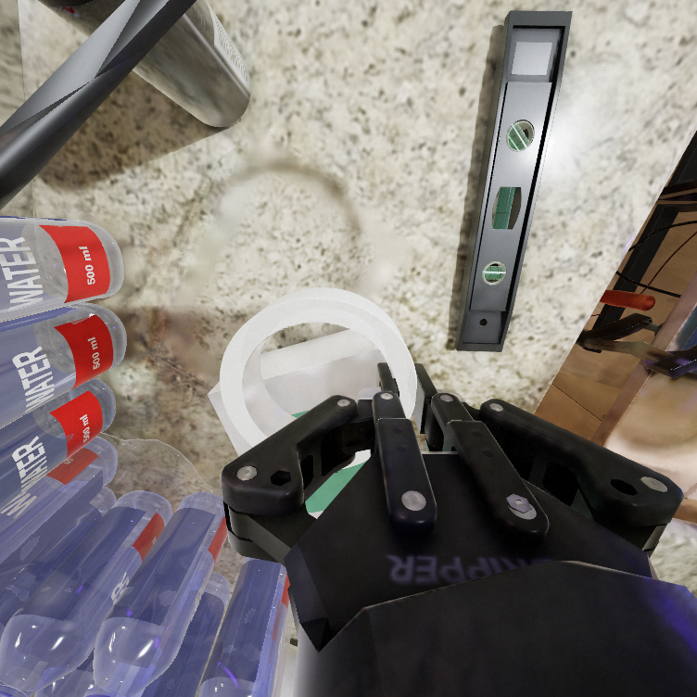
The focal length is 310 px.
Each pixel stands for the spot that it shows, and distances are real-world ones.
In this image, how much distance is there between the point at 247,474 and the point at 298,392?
5.47 inches

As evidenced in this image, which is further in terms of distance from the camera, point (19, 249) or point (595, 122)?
point (595, 122)

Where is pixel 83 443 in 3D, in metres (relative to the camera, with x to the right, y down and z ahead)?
(-0.236, 0.085, 0.272)

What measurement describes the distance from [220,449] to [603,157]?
422 millimetres

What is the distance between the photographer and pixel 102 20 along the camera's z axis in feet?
0.370

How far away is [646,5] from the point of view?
19.7 cm

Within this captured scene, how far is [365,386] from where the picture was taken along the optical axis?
0.221 meters

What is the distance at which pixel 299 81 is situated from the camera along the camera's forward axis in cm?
21.4

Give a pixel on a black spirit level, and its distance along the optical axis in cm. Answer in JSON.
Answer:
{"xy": [513, 169], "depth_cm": 21.7}

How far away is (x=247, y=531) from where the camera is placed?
0.280 ft

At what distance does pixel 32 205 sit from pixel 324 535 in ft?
1.126

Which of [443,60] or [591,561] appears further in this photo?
[443,60]

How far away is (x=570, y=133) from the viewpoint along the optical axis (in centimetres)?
22.1

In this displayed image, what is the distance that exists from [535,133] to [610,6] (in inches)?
3.37

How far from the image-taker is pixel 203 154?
9.10 inches

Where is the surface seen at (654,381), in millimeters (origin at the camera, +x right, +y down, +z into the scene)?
(336, 36, 336)

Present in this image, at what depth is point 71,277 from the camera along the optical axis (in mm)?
207

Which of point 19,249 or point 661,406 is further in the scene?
point 661,406
